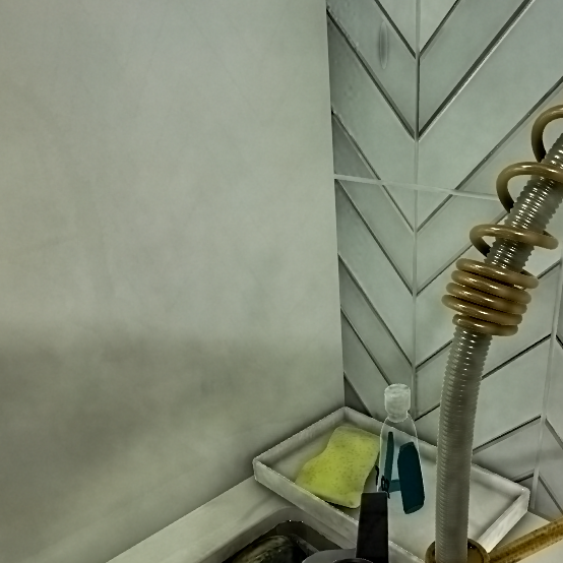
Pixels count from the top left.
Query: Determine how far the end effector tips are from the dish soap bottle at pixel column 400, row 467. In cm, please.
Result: roughly 39.2 centimetres
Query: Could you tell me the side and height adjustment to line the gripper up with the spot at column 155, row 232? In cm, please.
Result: 21.0 centimetres to the left, 8.5 centimetres up
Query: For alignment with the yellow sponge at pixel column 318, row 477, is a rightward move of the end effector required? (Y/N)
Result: N
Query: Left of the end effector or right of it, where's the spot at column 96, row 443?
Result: left
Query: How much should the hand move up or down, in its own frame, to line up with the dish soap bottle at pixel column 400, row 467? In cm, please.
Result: 13.1 centimetres down
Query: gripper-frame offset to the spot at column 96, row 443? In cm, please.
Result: 26.4 centimetres to the left, 8.9 centimetres down, 31.5 centimetres forward
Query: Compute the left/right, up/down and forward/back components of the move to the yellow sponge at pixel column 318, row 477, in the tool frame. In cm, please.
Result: 8.7 centimetres to the left, 15.5 centimetres down, 40.5 centimetres forward
